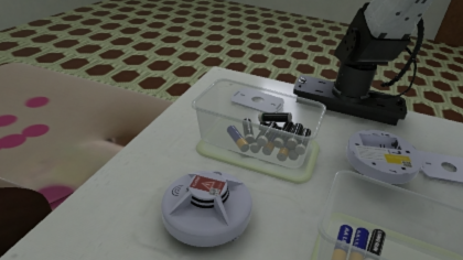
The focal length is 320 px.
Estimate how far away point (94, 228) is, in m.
0.326
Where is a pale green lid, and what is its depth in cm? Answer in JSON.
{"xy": [277, 170], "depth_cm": 42.6}
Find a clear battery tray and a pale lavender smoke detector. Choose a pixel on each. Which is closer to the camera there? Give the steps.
Clear battery tray: at (225, 99), depth ≈ 49.7 cm
Pale lavender smoke detector: at (374, 159), depth ≈ 40.7 cm
Depths: 40.7 < 49.7
Answer: pale lavender smoke detector
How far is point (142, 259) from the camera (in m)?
0.305
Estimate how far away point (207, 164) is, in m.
0.423
